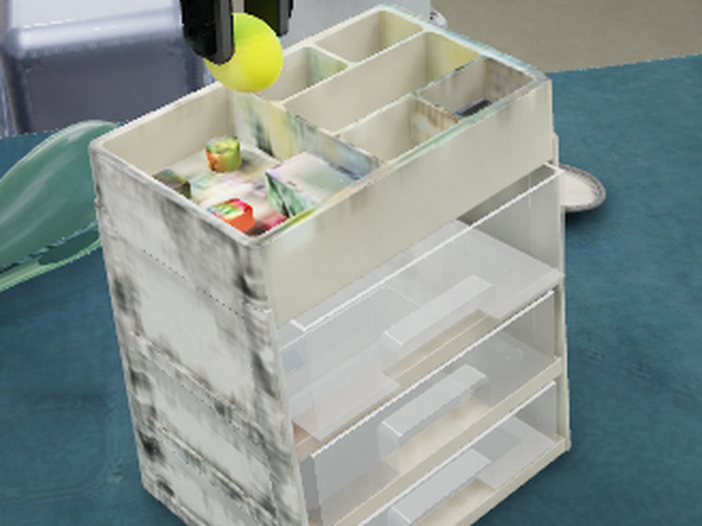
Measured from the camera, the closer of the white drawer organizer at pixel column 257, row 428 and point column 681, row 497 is the white drawer organizer at pixel column 257, row 428.
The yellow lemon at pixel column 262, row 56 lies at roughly 51.8 cm from the camera.
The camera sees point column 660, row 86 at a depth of 111.8 cm.
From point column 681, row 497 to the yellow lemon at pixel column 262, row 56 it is 37.9 cm.
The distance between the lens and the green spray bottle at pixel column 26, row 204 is 85.4 cm.
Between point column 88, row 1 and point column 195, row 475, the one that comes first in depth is point column 195, row 475.
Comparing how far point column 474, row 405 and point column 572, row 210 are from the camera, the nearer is point column 474, row 405.
